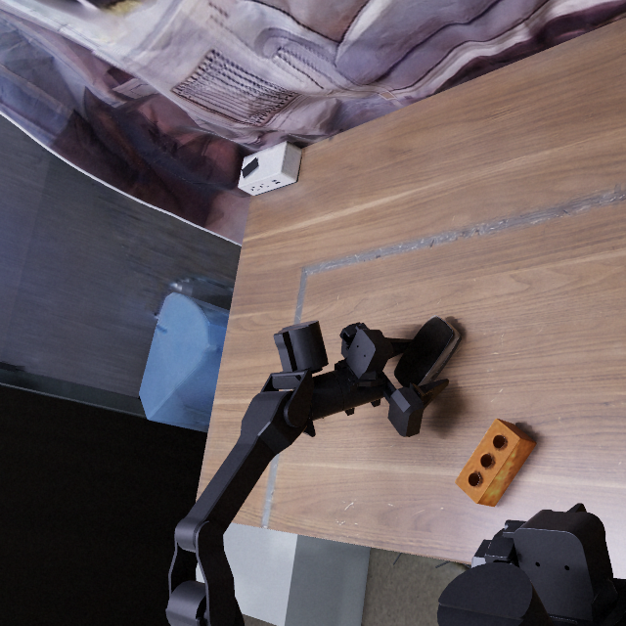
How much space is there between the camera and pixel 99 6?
3.814ft

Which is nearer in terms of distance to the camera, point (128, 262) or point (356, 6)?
point (356, 6)

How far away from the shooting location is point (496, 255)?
1052 millimetres

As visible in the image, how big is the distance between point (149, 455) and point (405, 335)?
181.0cm

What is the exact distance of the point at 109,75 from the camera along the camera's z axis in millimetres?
1357

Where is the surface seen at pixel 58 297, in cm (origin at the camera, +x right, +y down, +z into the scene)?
(-89.7, -5.3, 260.2)

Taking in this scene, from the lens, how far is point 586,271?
0.940 m

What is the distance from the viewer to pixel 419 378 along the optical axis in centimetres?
105.6

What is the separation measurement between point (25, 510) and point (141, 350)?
700 mm

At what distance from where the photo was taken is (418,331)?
1.121 meters

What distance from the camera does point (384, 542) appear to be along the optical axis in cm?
105.5

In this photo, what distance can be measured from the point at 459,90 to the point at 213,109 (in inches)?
17.23

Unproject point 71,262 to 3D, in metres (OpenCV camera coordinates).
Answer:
(-0.865, -0.181, 2.652)

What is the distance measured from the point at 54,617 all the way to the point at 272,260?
5.395 feet

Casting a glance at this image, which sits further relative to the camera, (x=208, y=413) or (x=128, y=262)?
(x=128, y=262)

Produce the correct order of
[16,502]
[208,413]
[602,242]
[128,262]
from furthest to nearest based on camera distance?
[128,262] > [208,413] > [16,502] > [602,242]

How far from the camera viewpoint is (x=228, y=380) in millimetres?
1450
